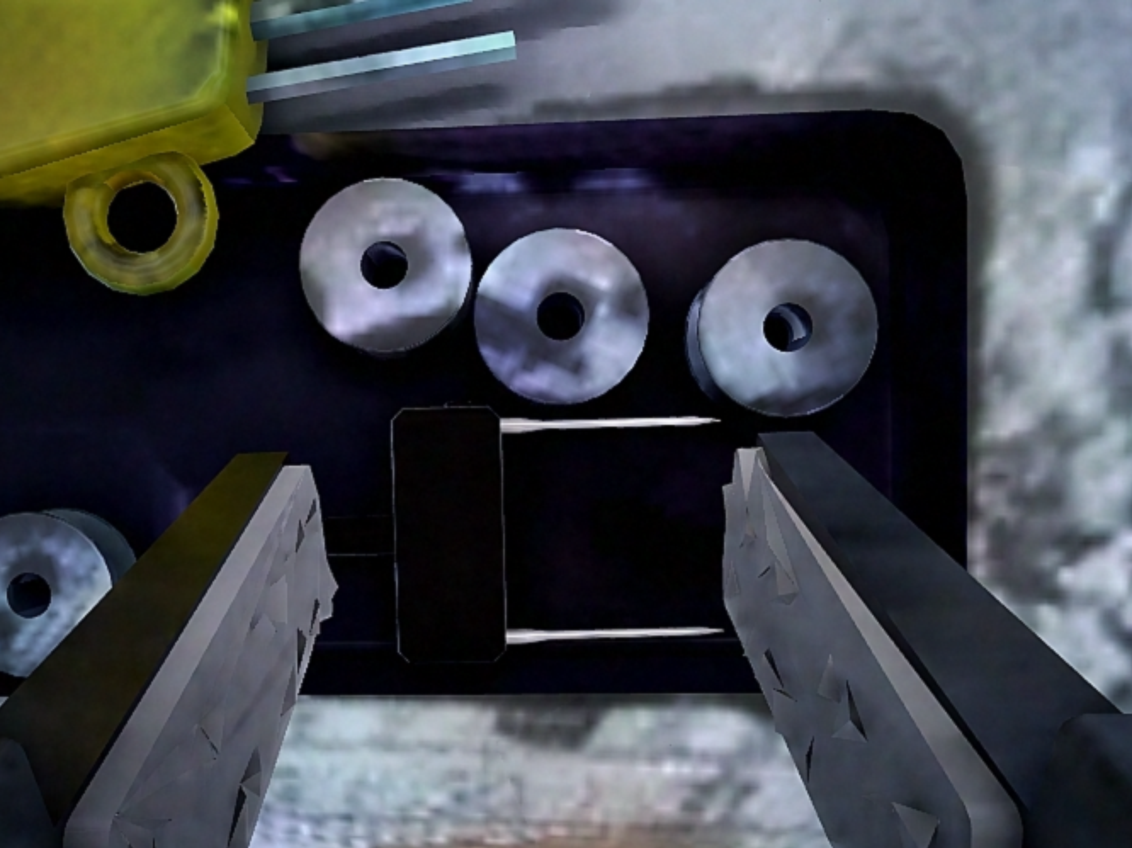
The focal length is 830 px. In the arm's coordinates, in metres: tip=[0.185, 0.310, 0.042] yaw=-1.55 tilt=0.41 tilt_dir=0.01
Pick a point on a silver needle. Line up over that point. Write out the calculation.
Silver needle: pixel (514, 636)
Where the gripper would land: (522, 505)
Gap right in the picture ~ -0.002 m
Gap up in the picture ~ -0.017 m
Picture right, in the arm's axes = (cos(yaw), sin(yaw)) = (cos(-1.55), sin(-1.55)) = (0.021, -1.000)
Picture up, in the arm's axes = (-sin(yaw), cos(yaw)) = (1.000, 0.021)
Move = gap right * picture right + gap up * picture up = -0.002 * (0.021, -1.000) + (-0.017) * (1.000, 0.021) = (-0.017, 0.002) m
Target = tip + move = (0.185, 0.310) + (-0.017, 0.002) = (0.168, 0.312) m
Length of the move = sqrt((-0.017)**2 + 0.002**2) = 0.017 m
Lined up already (within 0.02 m)? 0.017 < 0.02, so yes
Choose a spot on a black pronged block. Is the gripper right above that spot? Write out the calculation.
Black pronged block: pixel (437, 570)
Where the gripper would land: (522, 505)
Gap right in the picture ~ -0.011 m
Gap up in the picture ~ -0.008 m
Picture right, in the arm's axes = (cos(yaw), sin(yaw)) = (cos(-1.55), sin(-1.55)) = (0.021, -1.000)
Picture up, in the arm's axes = (-sin(yaw), cos(yaw)) = (1.000, 0.021)
Move = gap right * picture right + gap up * picture up = -0.011 * (0.021, -1.000) + (-0.008) * (1.000, 0.021) = (-0.008, 0.011) m
Target = tip + move = (0.185, 0.310) + (-0.008, 0.011) = (0.177, 0.321) m
Length of the move = sqrt((-0.008)**2 + 0.011**2) = 0.014 m
Lined up (within 0.02 m)? 0.014 < 0.02, so yes
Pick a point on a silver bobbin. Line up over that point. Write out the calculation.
Silver bobbin: pixel (345, 220)
Where the gripper would land: (522, 505)
Gap right in the picture ~ -0.021 m
Gap up in the picture ~ 0.037 m
Picture right, in the arm's axes = (cos(yaw), sin(yaw)) = (cos(-1.55), sin(-1.55)) = (0.021, -1.000)
Picture up, in the arm's axes = (-sin(yaw), cos(yaw)) = (1.000, 0.021)
Move = gap right * picture right + gap up * picture up = -0.021 * (0.021, -1.000) + 0.037 * (1.000, 0.021) = (0.037, 0.022) m
Target = tip + move = (0.185, 0.310) + (0.037, 0.022) = (0.222, 0.332) m
Length of the move = sqrt(0.037**2 + 0.022**2) = 0.043 m
Lined up already (within 0.02 m)? 0.043 >= 0.02, so no
